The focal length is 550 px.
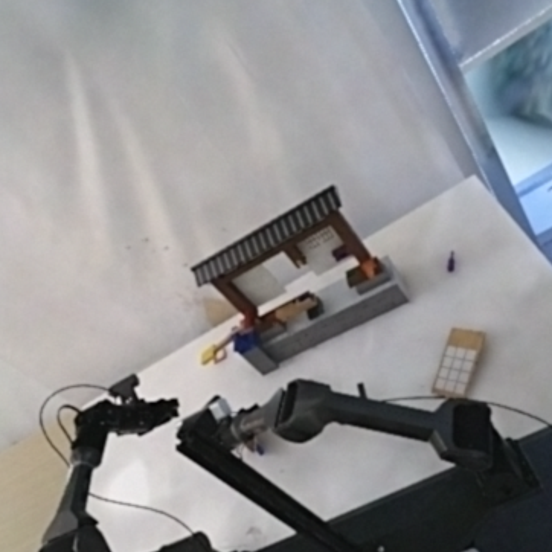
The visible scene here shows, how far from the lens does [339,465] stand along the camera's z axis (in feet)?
3.806

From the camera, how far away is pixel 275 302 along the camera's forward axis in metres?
1.654

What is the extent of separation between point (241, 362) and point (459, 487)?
0.736 m

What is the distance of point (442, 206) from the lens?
58.99 inches

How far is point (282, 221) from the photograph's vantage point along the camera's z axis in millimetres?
1216

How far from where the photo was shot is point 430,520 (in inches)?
38.14

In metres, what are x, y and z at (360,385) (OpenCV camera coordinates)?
(0.181, 0.236, 1.181)

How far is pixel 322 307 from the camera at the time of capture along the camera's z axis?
1388mm

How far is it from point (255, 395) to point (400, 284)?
1.561ft

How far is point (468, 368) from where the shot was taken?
1113 millimetres

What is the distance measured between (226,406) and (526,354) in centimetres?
64.5

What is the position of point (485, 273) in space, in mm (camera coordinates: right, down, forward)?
(479, -4, 1268)

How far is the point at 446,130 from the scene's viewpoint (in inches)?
71.44
